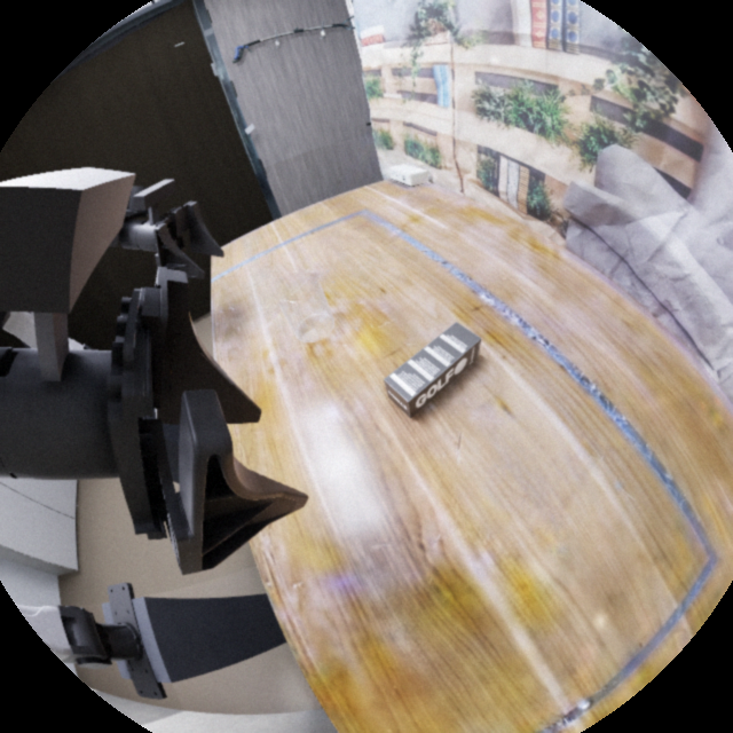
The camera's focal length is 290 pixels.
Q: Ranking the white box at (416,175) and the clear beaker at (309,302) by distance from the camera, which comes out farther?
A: The white box.
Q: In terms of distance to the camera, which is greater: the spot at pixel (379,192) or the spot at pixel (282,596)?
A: The spot at pixel (379,192).
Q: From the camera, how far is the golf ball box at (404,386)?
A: ~33.0 centimetres.
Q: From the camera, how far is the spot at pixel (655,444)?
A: ~23.9 centimetres.
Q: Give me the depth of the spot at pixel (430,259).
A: ~53.8 centimetres.
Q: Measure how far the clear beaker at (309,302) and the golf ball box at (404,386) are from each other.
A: ~18.2 centimetres.
